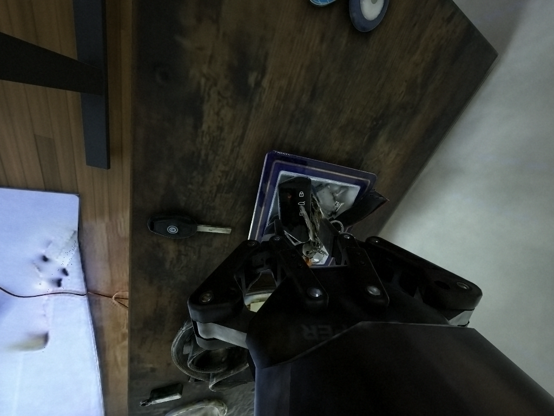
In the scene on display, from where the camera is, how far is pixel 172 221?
0.18 m

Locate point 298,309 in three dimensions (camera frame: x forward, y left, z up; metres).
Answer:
(0.072, -0.009, -0.043)

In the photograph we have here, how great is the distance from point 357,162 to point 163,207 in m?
0.24

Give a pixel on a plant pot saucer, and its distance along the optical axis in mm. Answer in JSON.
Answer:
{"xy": [205, 402], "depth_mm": 425}

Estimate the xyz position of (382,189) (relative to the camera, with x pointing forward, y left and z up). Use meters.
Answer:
(0.252, -0.156, 0.028)

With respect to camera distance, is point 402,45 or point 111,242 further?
point 111,242

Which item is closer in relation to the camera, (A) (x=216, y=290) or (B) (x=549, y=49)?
(A) (x=216, y=290)

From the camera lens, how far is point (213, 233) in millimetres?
219

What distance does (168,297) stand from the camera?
25.1cm

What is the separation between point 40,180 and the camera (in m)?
0.75

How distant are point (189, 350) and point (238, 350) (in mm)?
92

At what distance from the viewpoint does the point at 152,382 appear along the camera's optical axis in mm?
344

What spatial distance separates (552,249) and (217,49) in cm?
34.4

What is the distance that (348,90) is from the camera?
0.18 m

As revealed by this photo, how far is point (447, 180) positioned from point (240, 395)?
703 mm

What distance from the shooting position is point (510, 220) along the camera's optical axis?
0.18 meters

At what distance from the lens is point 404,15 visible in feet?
0.53

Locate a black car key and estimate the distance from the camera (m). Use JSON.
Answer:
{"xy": [176, 225], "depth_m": 0.189}

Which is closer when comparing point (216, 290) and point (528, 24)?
point (216, 290)
